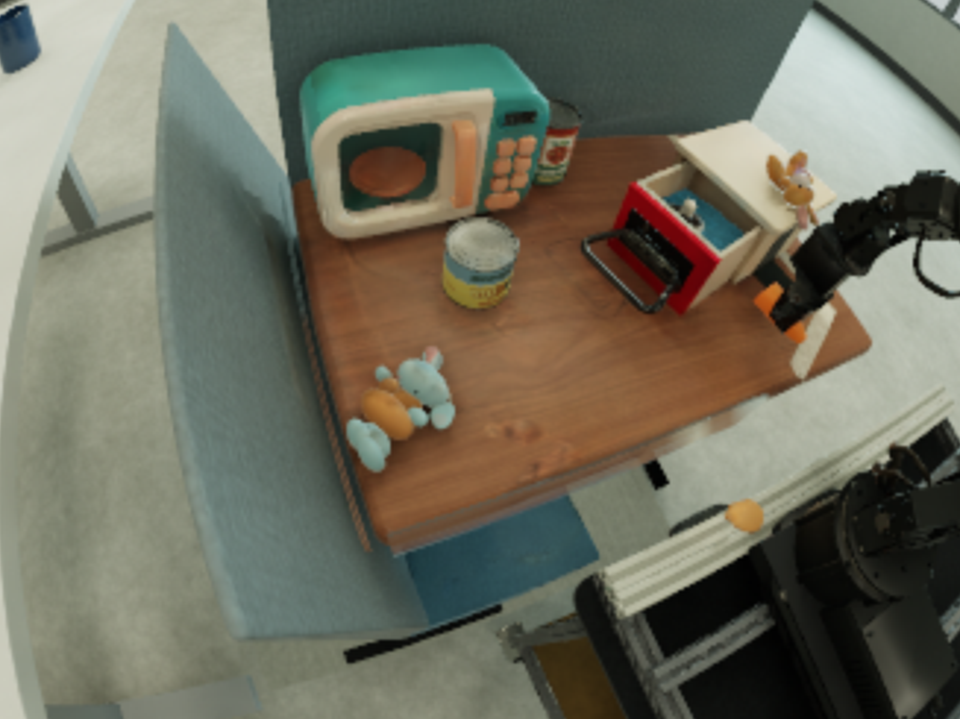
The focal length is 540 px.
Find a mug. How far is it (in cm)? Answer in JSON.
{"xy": [22, 51], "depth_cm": 45.1}
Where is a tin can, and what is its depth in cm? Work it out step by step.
Pixel: (471, 280)
Endpoints: (481, 217), (481, 308)
Apparent size = 308 - 217 = 91 px
True size ≈ 8.2 cm
Depth = focal length · true size / apparent size = 540 · 8.2 / 91 = 48.7 cm
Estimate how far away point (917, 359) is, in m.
1.58
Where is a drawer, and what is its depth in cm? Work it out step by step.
Pixel: (659, 247)
Endpoints: (625, 199), (718, 284)
Apparent size = √((718 - 625)² + (284 - 199)²) = 126 px
True size ≈ 12.6 cm
Depth = focal length · true size / apparent size = 540 · 12.6 / 126 = 54.0 cm
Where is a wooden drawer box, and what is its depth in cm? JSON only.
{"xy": [764, 201], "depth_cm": 50.9}
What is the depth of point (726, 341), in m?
0.53
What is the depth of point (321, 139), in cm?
37.9
